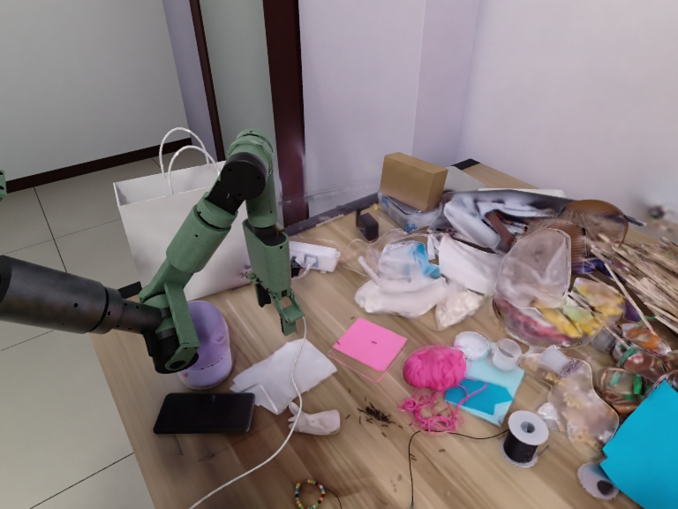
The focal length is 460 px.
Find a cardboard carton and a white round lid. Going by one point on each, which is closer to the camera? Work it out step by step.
Cardboard carton: at (407, 186), depth ≈ 122.7 cm
White round lid: at (475, 350), depth ≈ 92.1 cm
Depths: 92.1 < 122.7
Answer: white round lid
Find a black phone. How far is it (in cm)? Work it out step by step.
Location: (189, 418)
Opposite edges: (158, 413), (252, 413)
Size in pixels = 252 − 158 = 94 px
Actual size ≈ 16.5 cm
Distance from the camera = focal length × actual size / size in pixels = 460 × 16.5 / 94 = 80.7 cm
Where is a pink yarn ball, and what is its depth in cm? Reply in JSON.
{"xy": [432, 365], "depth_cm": 82.3}
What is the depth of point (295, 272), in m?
0.797
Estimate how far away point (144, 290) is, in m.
0.737
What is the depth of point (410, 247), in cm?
105.4
